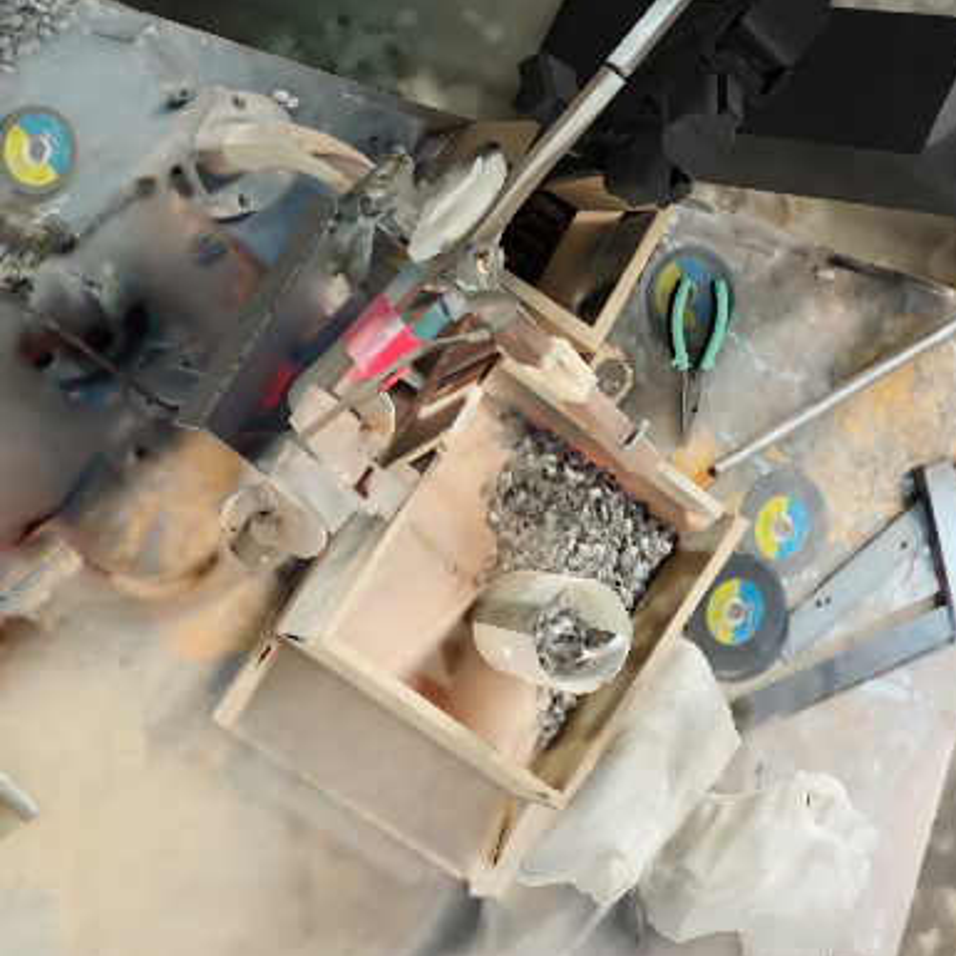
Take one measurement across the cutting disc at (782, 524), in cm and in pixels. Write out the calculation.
Physical size ~ 8.3 cm
Edges: (759, 557), (812, 484)
Apparent size = sqrt((812 - 759)**2 + (557 - 484)**2) = 90 px
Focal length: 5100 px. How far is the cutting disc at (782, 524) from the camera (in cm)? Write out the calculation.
Distance from the camera = focal length * physical size / apparent size = 5100 * 8.3 / 90 = 470.3 cm
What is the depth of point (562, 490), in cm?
442.6
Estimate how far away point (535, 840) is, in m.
4.448
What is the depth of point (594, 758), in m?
4.422
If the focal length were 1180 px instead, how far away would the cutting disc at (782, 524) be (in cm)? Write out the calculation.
Distance from the camera = focal length * physical size / apparent size = 1180 * 8.3 / 90 = 108.8 cm
